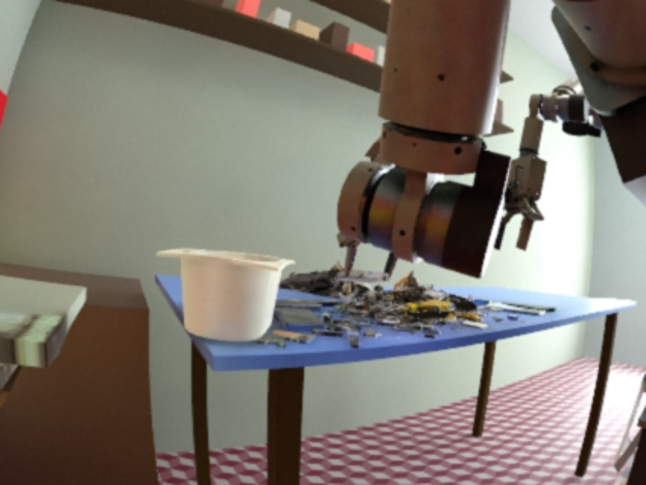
dist the point at <359, 99> to the white plastic tub near <247, 301>?
Answer: 5.0 feet.
Judging from the image, how far is the point at <177, 126> from the point at <28, 76>?
Answer: 2.1 feet.
Next: depth of the point at <202, 207> minus depth of the white plastic tub near <247, 301>.
Answer: 3.2 feet.
Of the point at <359, 99> and the point at <461, 365>, which sits deeper in the scene?
Answer: The point at <461, 365>.
Check whether the point at <497, 169> lies at a greater depth than the point at <28, 76>. Write 1 for yes and 0 for no.
Answer: 0
Camera-to-point at <177, 126> range?
Answer: 4.5 feet.
Compute the norm of the vector from the point at <497, 169> to the point at <461, 365>.
Answer: 7.2 feet.
